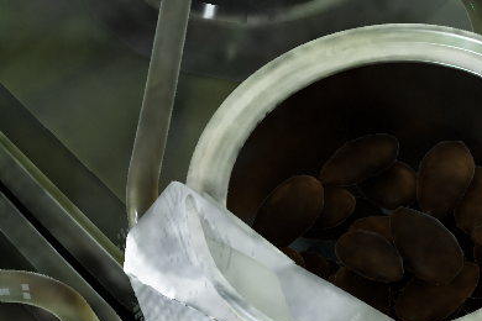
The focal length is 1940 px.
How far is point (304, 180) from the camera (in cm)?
42.8
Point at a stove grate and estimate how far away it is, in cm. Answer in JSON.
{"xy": [169, 40], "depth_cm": 46.0}
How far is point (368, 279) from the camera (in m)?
0.423
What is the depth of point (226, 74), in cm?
52.8
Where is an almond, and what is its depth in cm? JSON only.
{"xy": [289, 208], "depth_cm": 42.7}
